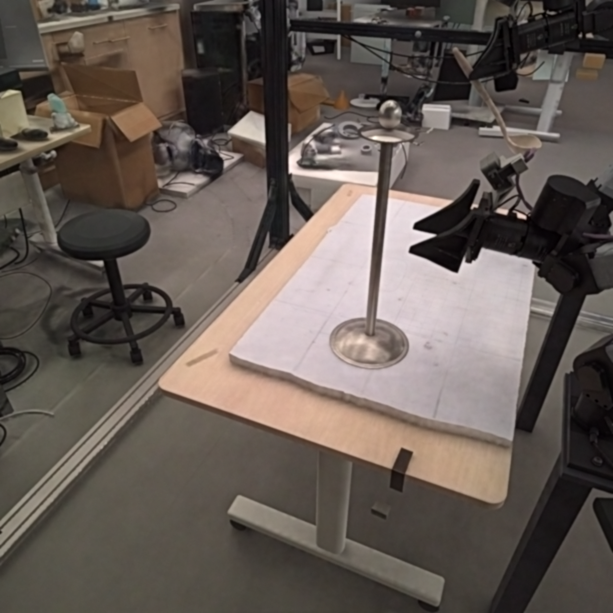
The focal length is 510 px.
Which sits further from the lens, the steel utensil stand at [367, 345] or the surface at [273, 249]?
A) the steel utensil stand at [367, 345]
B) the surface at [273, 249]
B
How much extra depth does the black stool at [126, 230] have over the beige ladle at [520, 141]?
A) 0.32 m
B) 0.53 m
B
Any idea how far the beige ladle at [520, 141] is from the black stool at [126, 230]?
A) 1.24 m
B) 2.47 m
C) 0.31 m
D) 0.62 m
A
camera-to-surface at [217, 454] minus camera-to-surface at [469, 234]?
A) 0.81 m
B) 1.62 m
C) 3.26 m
A
